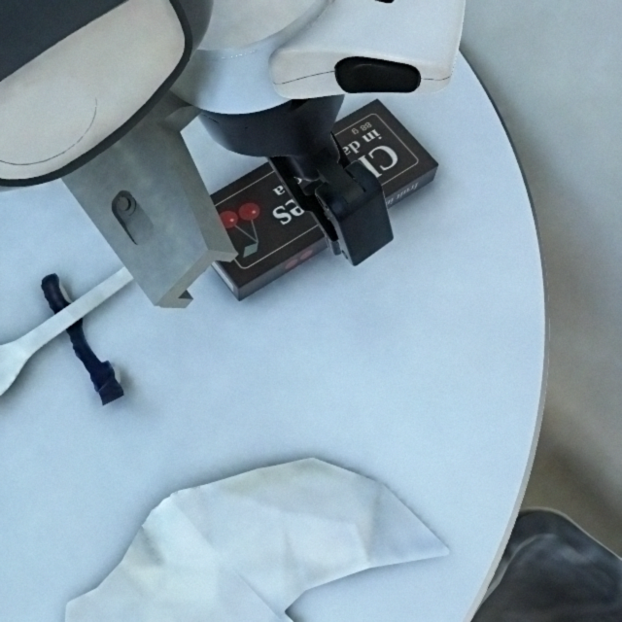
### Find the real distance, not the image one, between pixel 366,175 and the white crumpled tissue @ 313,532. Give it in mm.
182 mm

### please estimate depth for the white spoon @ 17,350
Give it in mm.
458 mm

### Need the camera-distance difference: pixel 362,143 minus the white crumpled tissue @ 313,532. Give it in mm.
99 mm

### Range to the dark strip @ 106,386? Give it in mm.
450 mm

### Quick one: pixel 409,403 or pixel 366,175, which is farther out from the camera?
pixel 409,403

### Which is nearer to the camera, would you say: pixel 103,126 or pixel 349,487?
pixel 103,126

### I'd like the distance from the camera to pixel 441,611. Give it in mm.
417 mm

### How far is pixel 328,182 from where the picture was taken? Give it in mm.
386 mm

